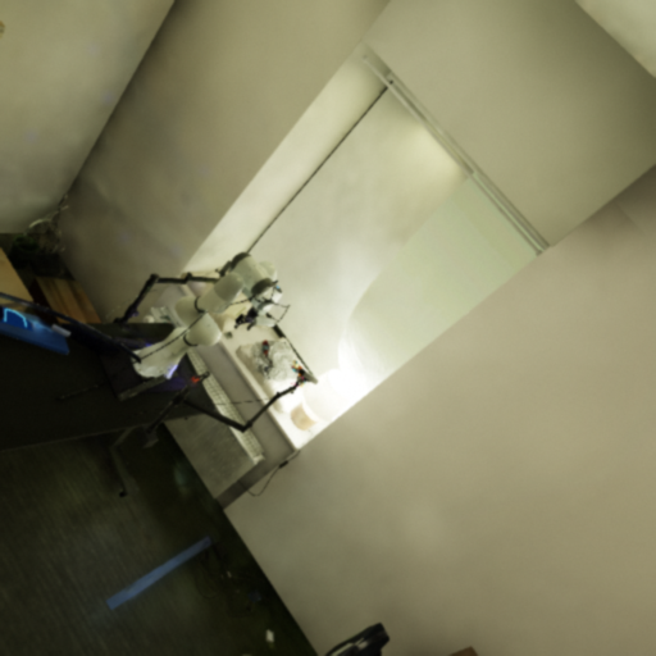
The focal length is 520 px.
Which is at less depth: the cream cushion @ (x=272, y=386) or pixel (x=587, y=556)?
Pixel (x=587, y=556)

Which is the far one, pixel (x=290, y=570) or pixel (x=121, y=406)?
Pixel (x=290, y=570)

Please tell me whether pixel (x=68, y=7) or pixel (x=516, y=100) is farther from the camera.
Pixel (x=68, y=7)

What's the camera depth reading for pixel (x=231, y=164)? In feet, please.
Approx. 9.1 ft

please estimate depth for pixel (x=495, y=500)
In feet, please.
Approx. 7.7 ft

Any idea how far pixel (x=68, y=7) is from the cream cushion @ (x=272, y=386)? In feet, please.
Approx. 6.9 ft

